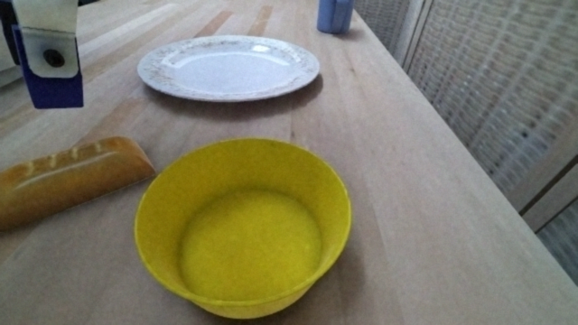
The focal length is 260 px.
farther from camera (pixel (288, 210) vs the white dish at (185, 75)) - The white dish at (185, 75).
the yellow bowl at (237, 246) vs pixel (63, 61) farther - The yellow bowl at (237, 246).
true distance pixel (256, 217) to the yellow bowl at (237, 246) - 2.7 cm.
